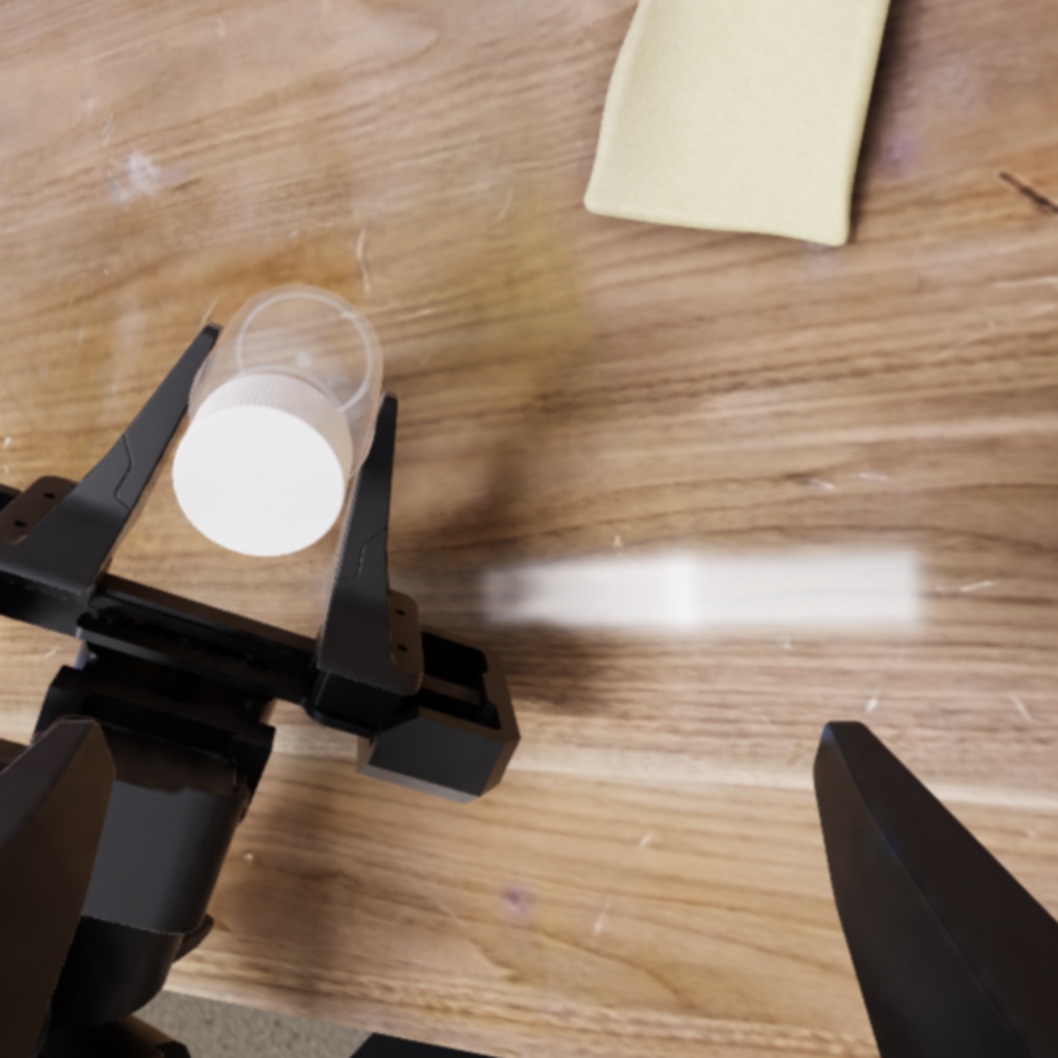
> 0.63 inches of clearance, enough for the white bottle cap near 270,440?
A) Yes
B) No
B) No
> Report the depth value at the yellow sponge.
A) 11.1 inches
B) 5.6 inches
A) 11.1 inches
